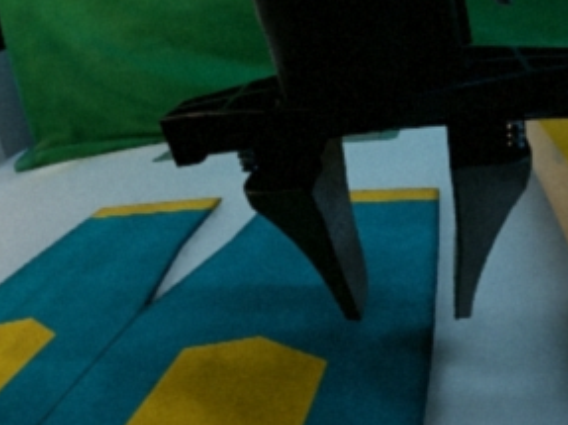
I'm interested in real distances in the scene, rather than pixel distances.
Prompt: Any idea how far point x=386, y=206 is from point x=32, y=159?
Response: 672 mm

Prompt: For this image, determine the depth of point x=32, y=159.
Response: 774 mm

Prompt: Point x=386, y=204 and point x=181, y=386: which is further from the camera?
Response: point x=386, y=204

